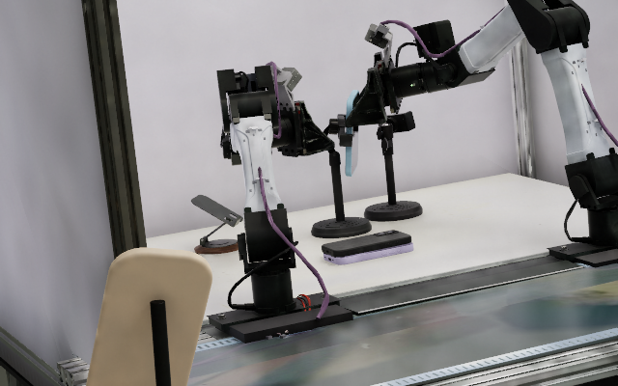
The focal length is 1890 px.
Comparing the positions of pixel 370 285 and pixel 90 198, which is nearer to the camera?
pixel 90 198

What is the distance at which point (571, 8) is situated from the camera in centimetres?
317.0

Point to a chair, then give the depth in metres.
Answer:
[162, 314], 2.201 metres

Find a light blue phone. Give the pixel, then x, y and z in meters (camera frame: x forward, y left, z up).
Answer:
(350,153), at (3.469, -0.075, 0.072)

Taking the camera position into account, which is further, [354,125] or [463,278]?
[354,125]

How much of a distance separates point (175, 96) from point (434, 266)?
73.1cm

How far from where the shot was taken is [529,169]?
13.019 ft

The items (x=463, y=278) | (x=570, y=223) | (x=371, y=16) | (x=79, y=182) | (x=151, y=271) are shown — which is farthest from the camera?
(x=371, y=16)

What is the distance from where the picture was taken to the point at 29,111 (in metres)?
2.847

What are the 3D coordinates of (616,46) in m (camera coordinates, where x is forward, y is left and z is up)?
(3.616, -0.589, 0.280)

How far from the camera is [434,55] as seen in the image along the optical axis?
336.8 cm

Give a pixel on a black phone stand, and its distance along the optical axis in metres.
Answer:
(391,207), 3.626 metres

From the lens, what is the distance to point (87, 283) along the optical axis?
2.708 m

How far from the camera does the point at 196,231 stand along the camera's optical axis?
145.35 inches

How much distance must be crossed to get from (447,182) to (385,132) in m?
0.353

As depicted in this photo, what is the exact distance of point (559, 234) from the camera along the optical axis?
334.8cm

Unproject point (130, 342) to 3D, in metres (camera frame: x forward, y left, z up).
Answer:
(2.250, 0.212, -0.178)

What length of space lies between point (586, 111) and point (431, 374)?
755 mm

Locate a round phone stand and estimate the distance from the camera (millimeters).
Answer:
(208,203), 3503 millimeters

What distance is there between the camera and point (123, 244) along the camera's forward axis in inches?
97.92

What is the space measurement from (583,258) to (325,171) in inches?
33.01
